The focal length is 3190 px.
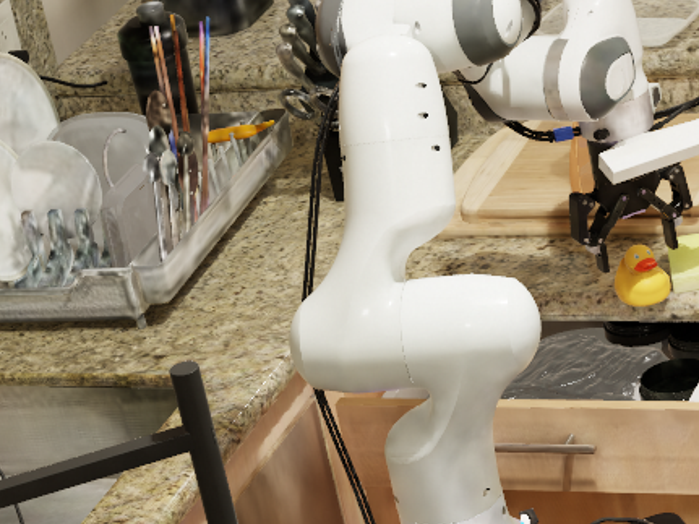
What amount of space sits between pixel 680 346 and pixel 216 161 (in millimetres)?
704

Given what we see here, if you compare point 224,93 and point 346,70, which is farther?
point 224,93

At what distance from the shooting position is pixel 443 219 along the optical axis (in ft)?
10.45

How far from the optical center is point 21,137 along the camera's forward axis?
13.953 ft

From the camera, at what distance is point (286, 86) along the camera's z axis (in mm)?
4446

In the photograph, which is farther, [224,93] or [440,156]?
[224,93]

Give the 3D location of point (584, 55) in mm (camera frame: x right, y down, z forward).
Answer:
(264, -231, 3579)

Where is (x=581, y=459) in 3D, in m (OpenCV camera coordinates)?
(0.272, 0.232, 3.734)

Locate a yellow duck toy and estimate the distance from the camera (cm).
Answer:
(634, 286), 379.4 cm

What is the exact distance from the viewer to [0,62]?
4203 millimetres

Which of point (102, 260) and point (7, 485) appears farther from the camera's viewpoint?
point (102, 260)

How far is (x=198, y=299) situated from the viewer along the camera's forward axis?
13.361 feet

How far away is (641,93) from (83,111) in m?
1.17

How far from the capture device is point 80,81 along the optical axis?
14.999ft

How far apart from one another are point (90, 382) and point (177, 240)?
22.5cm

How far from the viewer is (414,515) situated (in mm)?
3254

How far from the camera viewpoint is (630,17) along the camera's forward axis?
3.66 meters

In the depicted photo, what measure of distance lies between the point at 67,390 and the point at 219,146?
1.474ft
